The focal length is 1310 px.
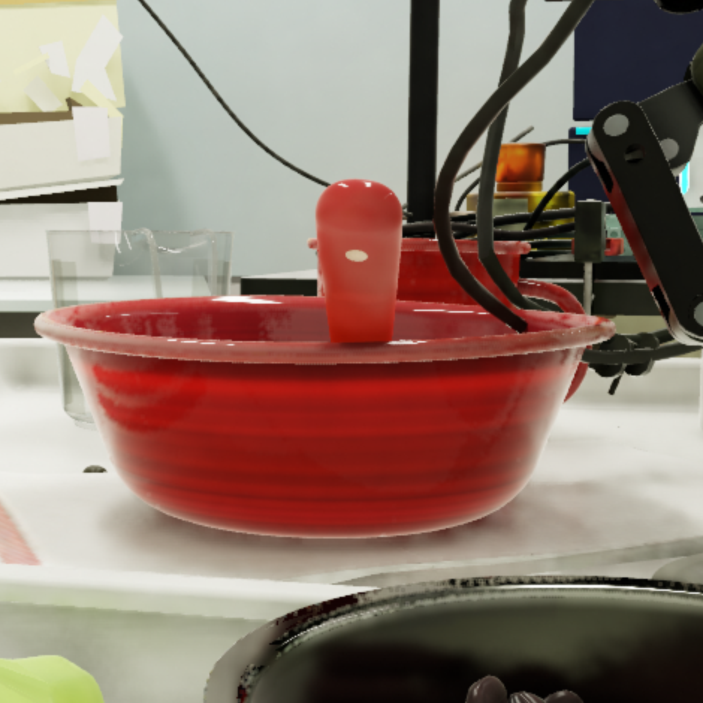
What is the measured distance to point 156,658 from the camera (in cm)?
23.2

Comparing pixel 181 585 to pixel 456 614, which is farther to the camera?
pixel 181 585

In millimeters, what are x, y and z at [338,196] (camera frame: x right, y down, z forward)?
(-3, -30, 257)

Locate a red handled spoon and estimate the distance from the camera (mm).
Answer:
(358, 293), 284 mm

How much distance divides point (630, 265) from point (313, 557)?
493 millimetres

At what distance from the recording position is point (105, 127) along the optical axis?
2.061 meters

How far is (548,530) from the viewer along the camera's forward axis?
359mm

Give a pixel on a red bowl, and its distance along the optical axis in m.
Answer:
(234, 422), 0.318 m

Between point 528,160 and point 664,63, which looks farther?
point 664,63

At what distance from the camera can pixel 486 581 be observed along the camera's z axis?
0.651 feet

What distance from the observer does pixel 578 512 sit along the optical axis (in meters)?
0.382

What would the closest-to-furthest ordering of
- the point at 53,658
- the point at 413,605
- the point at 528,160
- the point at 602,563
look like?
1. the point at 413,605
2. the point at 53,658
3. the point at 602,563
4. the point at 528,160

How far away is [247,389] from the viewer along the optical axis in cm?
31.3

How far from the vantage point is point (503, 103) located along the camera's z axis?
35.3 cm

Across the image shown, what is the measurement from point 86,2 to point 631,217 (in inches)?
77.19

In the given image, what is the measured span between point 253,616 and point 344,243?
0.083 meters

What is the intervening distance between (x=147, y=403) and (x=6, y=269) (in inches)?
71.99

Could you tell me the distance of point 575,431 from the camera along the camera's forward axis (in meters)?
0.563

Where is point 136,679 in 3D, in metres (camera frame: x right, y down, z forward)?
(-0.039, 0.059, 0.235)
